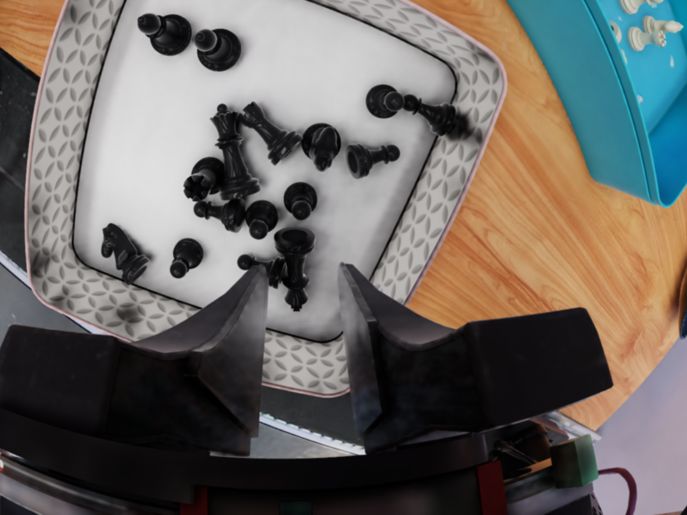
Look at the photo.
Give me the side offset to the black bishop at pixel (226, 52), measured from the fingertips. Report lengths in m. 0.028 m left
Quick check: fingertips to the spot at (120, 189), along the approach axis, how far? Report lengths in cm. 4.0 cm
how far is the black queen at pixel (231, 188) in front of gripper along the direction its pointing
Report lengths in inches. 1.0 in
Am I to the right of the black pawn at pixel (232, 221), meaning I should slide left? yes
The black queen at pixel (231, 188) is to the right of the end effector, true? no
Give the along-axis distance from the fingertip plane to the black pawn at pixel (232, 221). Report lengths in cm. 2.0 cm
